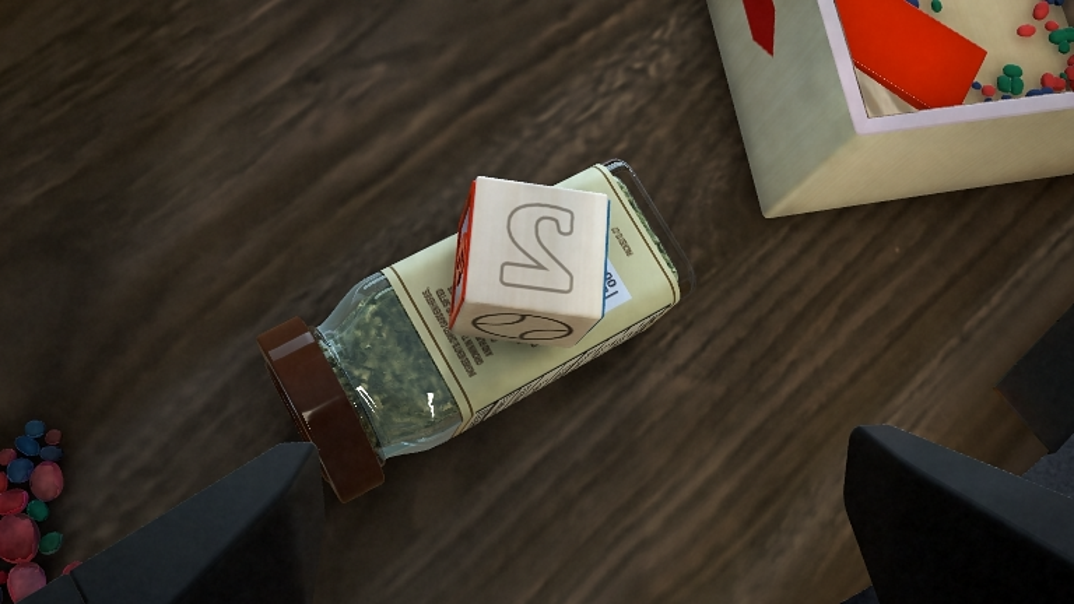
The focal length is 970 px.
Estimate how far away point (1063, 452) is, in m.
0.994
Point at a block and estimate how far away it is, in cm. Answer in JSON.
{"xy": [504, 256], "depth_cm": 20.9}
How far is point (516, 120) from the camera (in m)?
0.299
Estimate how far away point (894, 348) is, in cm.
30.0
